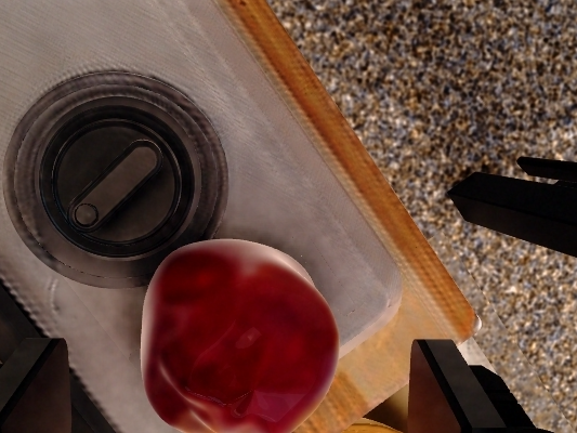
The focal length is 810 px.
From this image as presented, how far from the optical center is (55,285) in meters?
0.183

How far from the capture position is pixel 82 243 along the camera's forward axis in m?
0.173

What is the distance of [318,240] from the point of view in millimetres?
192

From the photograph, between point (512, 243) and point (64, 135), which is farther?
point (512, 243)

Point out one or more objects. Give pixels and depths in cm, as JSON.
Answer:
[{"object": "stove knob", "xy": [95, 198], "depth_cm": 16.1}]

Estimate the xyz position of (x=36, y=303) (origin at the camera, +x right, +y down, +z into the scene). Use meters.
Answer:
(-0.057, 0.020, 0.183)

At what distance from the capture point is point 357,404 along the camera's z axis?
0.694 ft

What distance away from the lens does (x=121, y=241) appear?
17.0 cm

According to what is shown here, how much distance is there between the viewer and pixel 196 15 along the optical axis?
0.596ft

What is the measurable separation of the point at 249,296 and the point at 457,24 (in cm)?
64.7

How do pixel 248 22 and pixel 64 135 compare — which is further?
pixel 248 22

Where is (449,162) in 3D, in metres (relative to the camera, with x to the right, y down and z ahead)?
(0.151, -0.050, 0.763)

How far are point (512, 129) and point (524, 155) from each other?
0.028 metres

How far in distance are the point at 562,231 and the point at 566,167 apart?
0.202 metres

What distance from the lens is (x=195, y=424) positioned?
165 millimetres

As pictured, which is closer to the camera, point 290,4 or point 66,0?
point 66,0

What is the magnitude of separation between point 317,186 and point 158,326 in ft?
0.171

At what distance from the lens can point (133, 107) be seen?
0.564ft
